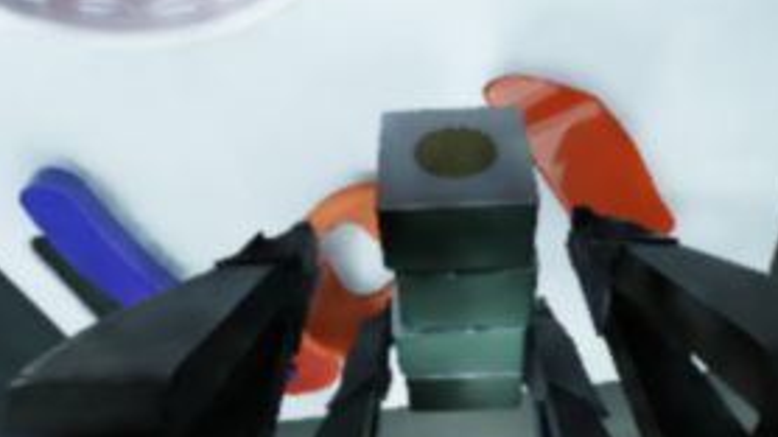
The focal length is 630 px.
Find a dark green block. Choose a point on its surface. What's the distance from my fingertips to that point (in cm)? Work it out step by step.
Where the fingertips would meet: pixel (442, 226), depth: about 15.3 cm
Dark green block: pixel (429, 292), depth: about 15.6 cm
Ahead = object depth - fingertip depth = 15.6 - 15.3 = 0.3 cm
Right of the fingertips: about -0.3 cm
Down from the fingertips: about 1.6 cm
Distance = sqrt(ahead^2 + right^2 + down^2) = sqrt(0.3^2 + (-0.3)^2 + 1.6^2) = 1.7 cm
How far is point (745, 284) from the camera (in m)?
0.10
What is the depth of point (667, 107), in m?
0.24
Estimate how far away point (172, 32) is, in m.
0.10
